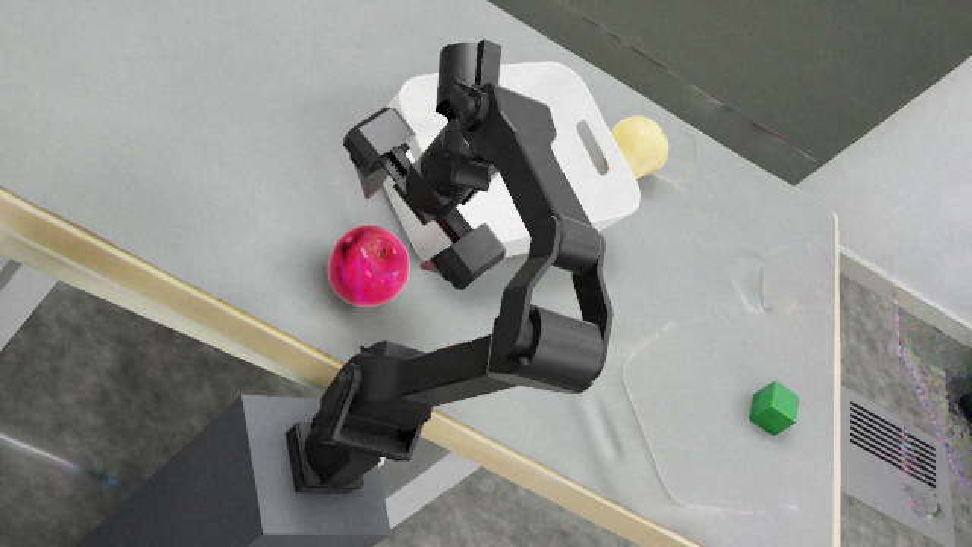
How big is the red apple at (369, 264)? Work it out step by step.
Physical size ≈ 8.2 cm
Edge pixels: (369, 224), (369, 306)
Apparent size = 306 - 224 = 82 px
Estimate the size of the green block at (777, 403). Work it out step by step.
Physical size ≈ 5.6 cm
Edge pixels: (761, 428), (787, 389)
Apparent size = √((787 - 761)² + (428 - 389)²) = 47 px
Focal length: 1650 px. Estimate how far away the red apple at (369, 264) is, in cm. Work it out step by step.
Depth = focal length · physical size / apparent size = 1650 · 8.2 / 82 = 165.0 cm
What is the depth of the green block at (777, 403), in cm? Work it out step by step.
Depth = focal length · physical size / apparent size = 1650 · 5.6 / 47 = 196.6 cm
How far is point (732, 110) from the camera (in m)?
3.112
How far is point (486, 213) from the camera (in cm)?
187.3
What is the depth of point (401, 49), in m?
1.927
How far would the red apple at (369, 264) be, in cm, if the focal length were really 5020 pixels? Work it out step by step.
Depth = focal length · physical size / apparent size = 5020 · 8.2 / 82 = 502.0 cm
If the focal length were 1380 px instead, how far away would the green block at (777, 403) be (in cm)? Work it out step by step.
Depth = focal length · physical size / apparent size = 1380 · 5.6 / 47 = 164.4 cm
